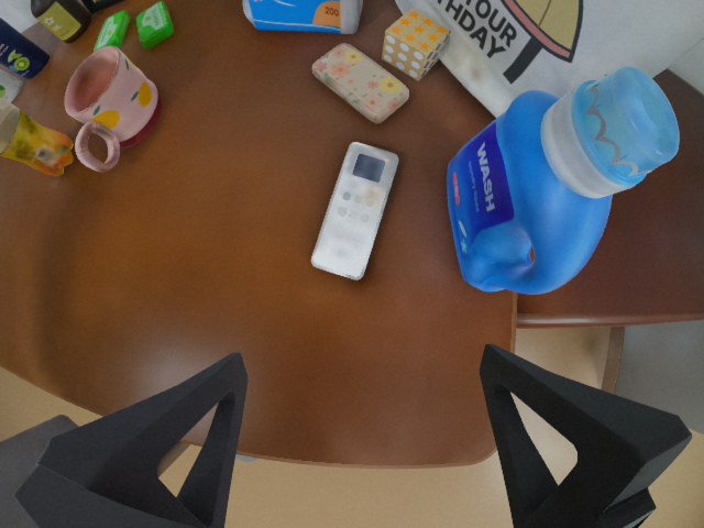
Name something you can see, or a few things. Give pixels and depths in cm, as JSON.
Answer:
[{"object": "white remote control", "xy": [339, 231], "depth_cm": 31.3}, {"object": "blue detergent bottle", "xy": [518, 199], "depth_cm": 18.5}, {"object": "pink mug", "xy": [111, 97], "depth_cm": 24.9}, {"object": "patterned cube", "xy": [419, 34], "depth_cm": 28.2}, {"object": "drink bottle", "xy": [42, 147], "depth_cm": 26.6}, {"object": "beige patterned case", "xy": [377, 101], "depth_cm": 31.4}]

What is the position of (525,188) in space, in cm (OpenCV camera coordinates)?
(10.7, -4.6, 17.5)

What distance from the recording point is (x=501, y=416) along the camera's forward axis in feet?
0.301

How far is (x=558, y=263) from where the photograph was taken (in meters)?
0.176

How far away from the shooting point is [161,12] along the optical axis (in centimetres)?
32.0

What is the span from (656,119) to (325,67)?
1.055 feet

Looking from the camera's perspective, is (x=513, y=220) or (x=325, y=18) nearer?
(x=513, y=220)

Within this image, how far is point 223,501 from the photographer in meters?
0.079

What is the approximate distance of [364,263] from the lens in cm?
31.2

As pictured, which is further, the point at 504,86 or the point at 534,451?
the point at 504,86

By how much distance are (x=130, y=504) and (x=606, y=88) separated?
0.688 ft

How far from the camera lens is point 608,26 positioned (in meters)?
0.130

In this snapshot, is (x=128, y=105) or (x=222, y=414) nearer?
(x=222, y=414)

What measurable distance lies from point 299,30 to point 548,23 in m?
0.295

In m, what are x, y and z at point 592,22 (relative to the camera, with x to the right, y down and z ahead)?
(0.174, -0.175, 0.140)

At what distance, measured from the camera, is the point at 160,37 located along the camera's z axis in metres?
0.331

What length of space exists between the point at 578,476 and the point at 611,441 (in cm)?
1.5

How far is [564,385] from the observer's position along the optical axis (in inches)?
2.59
